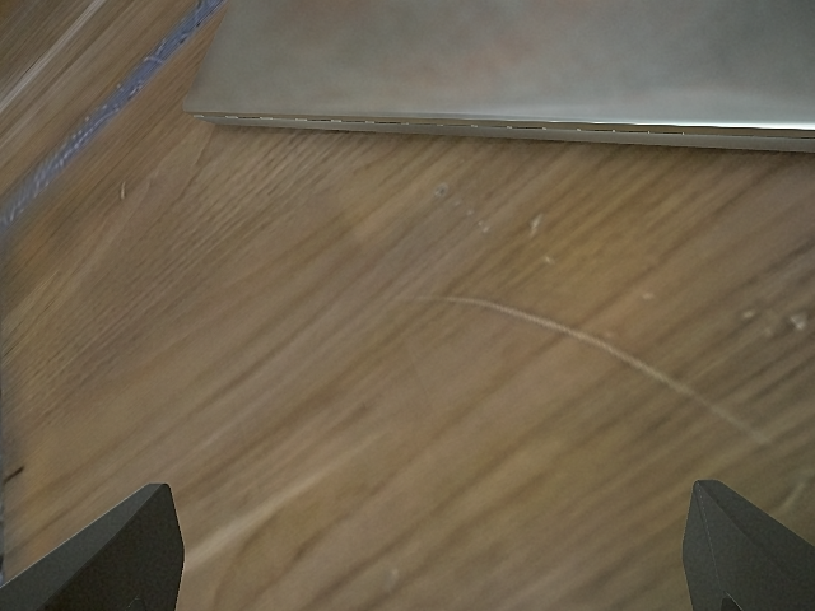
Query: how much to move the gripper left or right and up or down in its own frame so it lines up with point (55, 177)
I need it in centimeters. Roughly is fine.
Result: left by 19 cm, down by 6 cm
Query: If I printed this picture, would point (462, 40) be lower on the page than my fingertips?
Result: nope
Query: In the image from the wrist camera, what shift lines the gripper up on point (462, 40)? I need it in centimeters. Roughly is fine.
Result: right by 1 cm, up by 3 cm
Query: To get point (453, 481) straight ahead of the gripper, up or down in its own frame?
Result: down
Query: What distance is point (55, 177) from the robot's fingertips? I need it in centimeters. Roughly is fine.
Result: 36 cm
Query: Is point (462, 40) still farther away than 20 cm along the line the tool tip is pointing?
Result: nope
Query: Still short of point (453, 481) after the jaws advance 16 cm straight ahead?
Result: nope
